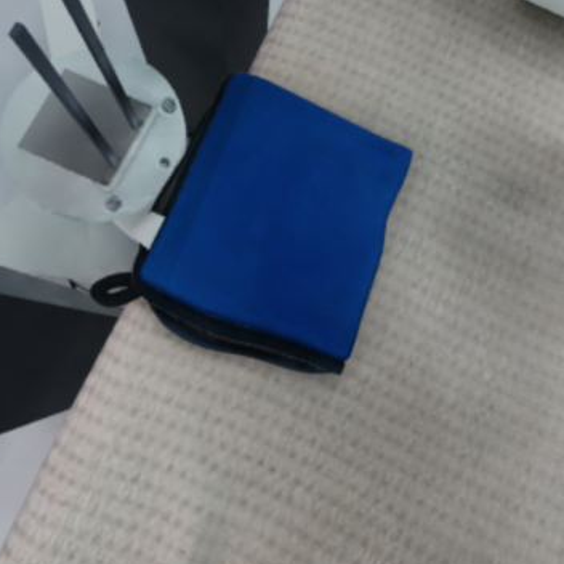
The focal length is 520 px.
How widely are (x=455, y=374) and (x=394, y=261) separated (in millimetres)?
76

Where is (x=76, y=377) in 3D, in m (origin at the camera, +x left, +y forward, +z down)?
(0.272, 0.700, 0.123)

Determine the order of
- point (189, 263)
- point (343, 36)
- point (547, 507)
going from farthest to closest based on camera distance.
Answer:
point (343, 36) → point (547, 507) → point (189, 263)

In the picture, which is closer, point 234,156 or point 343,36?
point 234,156

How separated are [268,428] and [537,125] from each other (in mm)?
266

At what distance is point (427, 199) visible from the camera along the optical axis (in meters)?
0.332

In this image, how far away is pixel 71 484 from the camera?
0.984 ft

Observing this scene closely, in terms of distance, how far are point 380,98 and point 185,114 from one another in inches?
25.08

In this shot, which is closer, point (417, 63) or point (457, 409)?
point (457, 409)

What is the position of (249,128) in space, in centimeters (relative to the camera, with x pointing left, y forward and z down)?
(2.0, 30.8, -9.4)

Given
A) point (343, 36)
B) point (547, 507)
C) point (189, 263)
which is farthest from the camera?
point (343, 36)

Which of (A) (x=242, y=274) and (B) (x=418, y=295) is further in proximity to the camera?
(B) (x=418, y=295)

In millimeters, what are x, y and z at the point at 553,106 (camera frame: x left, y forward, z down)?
(-188, 345, -122)

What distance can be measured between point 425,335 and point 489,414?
0.192 ft

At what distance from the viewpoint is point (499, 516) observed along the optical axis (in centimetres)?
31.2

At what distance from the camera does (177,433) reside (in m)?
0.306

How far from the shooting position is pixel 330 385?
31.5cm

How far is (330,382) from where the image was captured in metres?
0.315

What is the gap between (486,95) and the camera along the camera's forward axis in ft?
1.126

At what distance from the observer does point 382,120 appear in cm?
33.6

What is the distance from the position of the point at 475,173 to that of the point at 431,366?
0.129 metres

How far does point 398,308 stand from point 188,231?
0.136m

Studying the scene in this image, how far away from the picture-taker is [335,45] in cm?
34.1
